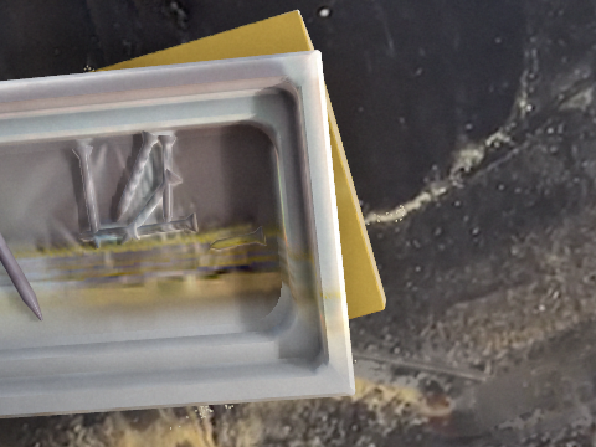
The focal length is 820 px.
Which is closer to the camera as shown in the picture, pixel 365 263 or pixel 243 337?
pixel 243 337

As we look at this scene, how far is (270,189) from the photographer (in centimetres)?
19.9

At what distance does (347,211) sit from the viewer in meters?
0.217

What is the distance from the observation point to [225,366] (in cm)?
19.3

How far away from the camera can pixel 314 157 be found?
0.607ft

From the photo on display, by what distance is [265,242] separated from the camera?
197 millimetres

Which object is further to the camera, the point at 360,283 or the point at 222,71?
the point at 360,283

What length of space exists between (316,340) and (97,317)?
55mm

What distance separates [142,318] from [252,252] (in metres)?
0.032

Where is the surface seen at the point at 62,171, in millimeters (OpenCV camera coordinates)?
(-58, -13, 205)

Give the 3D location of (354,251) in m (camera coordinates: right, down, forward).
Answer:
(0.015, 0.007, 0.216)

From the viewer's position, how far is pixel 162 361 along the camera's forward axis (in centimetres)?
19.6

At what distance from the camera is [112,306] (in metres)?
0.203

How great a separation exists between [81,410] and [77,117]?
6.9cm

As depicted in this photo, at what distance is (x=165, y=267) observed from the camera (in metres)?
0.202
